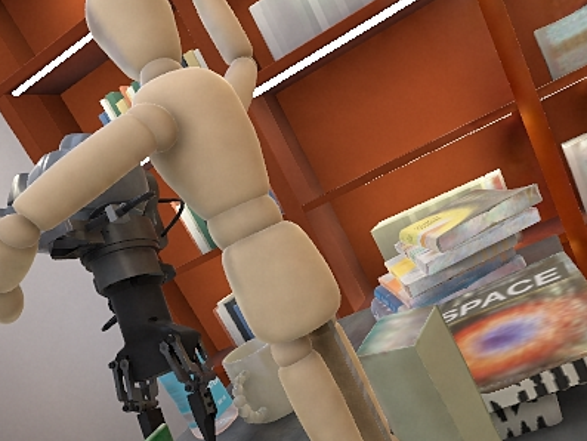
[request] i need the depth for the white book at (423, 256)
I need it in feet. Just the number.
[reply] 2.1
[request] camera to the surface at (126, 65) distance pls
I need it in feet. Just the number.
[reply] 0.7
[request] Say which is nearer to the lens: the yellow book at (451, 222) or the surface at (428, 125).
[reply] yellow book at (451, 222)
